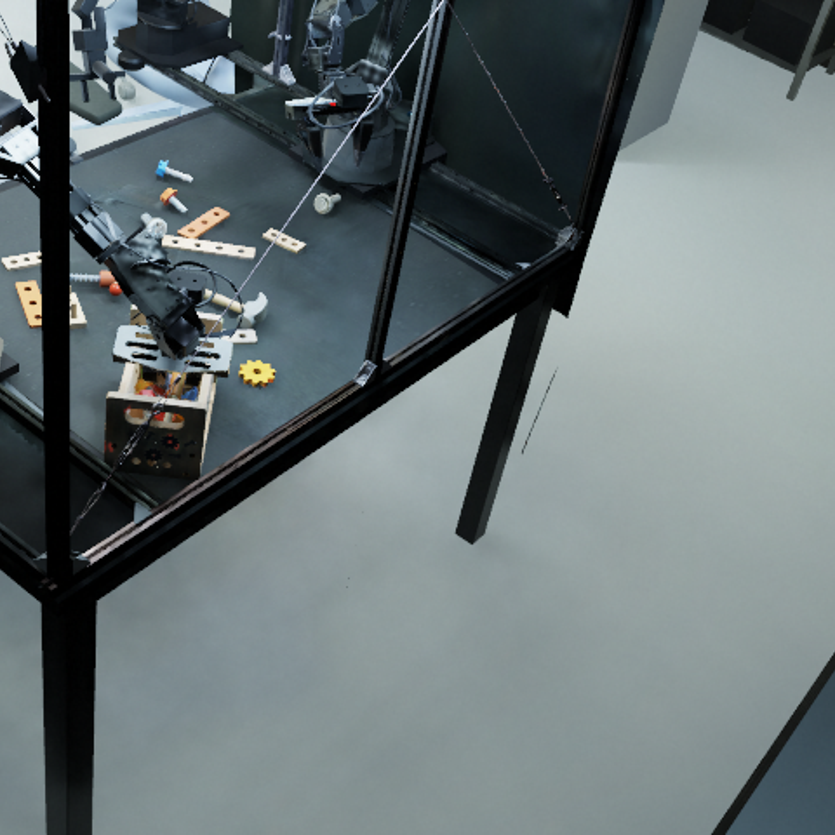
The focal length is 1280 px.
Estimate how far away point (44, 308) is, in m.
1.28
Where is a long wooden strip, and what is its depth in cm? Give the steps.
Pixel: (192, 247)
Opposite edges: (162, 240), (253, 254)
Span in the image = √((253 − 162)² + (254 − 240)²) = 92 px
Physical span ≈ 15.2 cm
Distance from the camera = focal length × physical span ÷ span in the image = 1280 × 15.2 ÷ 92 = 211.5 cm
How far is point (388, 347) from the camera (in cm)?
204.2
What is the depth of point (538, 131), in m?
2.31
